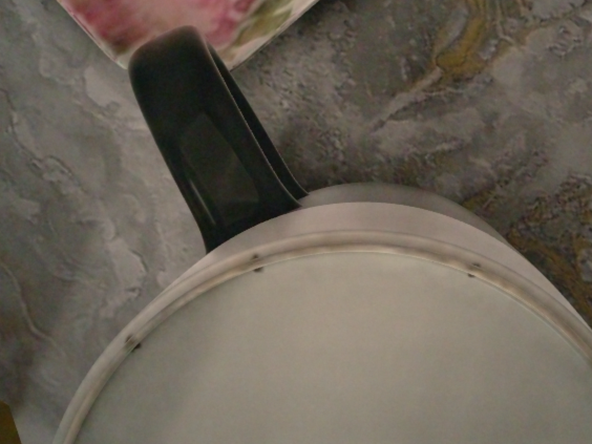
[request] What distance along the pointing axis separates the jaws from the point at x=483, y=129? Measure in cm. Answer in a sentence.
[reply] Only counting the approach direction, the point at x=483, y=129 is forward of the fingertip plane by 9 centimetres.
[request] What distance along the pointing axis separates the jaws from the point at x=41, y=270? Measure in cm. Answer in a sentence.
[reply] Only counting the approach direction, the point at x=41, y=270 is forward of the fingertip plane by 8 centimetres.
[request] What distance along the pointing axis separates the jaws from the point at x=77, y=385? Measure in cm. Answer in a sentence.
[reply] Only counting the approach direction, the point at x=77, y=385 is forward of the fingertip plane by 6 centimetres.
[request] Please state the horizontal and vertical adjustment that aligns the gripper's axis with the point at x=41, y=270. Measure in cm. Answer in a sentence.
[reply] The in-plane displacement from the gripper axis to the point at x=41, y=270 amounts to 8 centimetres to the left and 3 centimetres down.
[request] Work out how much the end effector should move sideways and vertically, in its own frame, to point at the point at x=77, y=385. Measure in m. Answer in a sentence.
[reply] Aligning the claw with the point at x=77, y=385 in the gripper frame takes 0.07 metres to the left and 0.05 metres down.
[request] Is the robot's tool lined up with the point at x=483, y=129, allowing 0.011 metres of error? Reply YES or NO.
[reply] NO.
